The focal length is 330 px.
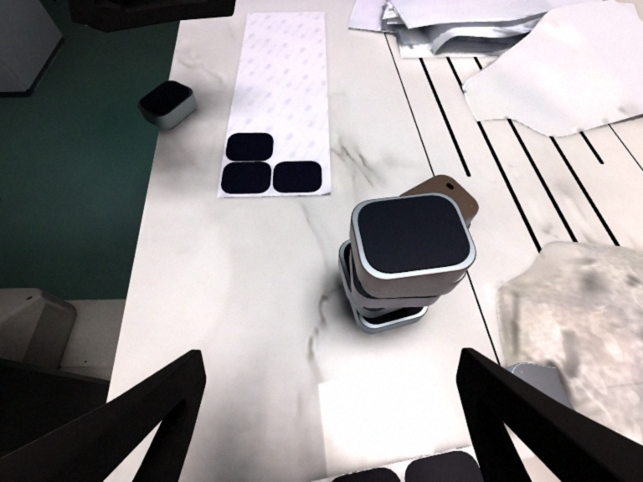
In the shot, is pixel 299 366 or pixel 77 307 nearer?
pixel 299 366

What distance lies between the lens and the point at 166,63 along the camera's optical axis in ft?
5.49

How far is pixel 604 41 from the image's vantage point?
1.326ft

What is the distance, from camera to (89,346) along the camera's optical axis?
29.72 inches

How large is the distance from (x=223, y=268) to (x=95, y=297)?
101.5 cm

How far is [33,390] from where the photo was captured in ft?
1.64

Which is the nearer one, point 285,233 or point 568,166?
point 285,233

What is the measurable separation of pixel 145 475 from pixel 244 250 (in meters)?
0.23

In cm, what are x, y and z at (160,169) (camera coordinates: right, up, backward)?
(-17.6, 7.8, -36.4)

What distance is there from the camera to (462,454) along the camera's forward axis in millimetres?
227

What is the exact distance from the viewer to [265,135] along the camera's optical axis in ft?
1.24

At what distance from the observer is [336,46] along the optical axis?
469 mm

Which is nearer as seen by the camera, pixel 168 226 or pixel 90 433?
pixel 90 433

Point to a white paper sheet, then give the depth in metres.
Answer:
[558, 59], 0.405 metres

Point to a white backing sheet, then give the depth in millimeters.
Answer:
(299, 81), 429 millimeters

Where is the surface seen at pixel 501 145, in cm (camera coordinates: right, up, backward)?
(20.2, 10.7, -37.3)

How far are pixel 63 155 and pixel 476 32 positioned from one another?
5.207 ft

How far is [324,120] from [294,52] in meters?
0.14

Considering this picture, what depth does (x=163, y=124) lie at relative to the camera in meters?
0.38
